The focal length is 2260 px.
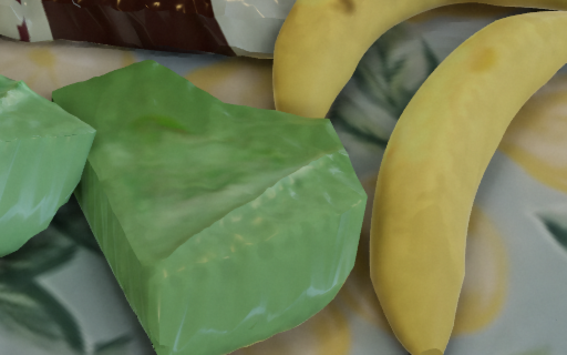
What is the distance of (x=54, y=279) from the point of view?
0.756 metres

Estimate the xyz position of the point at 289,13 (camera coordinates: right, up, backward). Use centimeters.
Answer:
(0.2, 6.1, -84.4)

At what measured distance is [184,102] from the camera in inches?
31.87

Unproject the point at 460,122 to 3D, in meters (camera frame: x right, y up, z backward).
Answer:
(0.062, 0.019, -0.794)

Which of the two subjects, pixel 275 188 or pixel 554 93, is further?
pixel 554 93

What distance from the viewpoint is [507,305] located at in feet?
2.512

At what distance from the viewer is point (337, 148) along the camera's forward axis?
784 millimetres

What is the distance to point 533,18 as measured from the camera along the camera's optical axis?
84.6 centimetres

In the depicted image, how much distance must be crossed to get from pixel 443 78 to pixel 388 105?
35 millimetres

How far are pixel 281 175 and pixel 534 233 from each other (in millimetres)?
96

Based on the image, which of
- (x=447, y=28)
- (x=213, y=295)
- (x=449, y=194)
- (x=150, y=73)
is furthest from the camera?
(x=447, y=28)

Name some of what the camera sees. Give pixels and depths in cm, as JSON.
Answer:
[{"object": "green packet", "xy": [204, 172], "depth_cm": 76.8}]

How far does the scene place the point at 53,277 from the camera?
0.757m

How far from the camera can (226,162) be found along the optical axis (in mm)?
774

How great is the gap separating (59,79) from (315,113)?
0.320 ft

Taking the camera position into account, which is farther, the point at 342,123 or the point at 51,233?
the point at 342,123

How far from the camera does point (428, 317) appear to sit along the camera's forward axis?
737 mm

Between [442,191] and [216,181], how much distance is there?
0.077 metres
